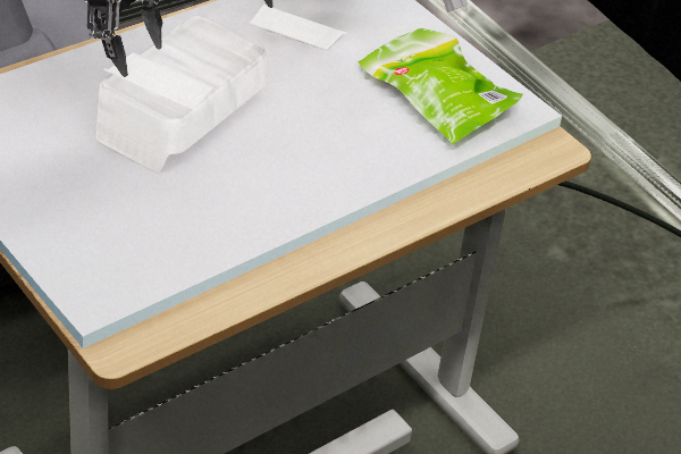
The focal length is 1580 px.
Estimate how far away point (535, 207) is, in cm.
312.5
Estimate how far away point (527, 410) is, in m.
2.711
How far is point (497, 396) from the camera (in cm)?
272.7
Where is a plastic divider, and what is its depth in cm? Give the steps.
Location: (277, 20)
Edge pixels: (256, 14), (335, 40)
Size in pixels = √((335 - 256)² + (40 - 14)²) = 83 px
Physical size ≈ 13.1 cm
Distance from the camera = focal length × physical size / size in pixels = 1580 × 13.1 / 83 = 249.4 cm
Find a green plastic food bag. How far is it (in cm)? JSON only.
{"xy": [445, 70], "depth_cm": 228.9}
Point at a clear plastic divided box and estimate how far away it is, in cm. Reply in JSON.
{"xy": [124, 120], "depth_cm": 207.9}
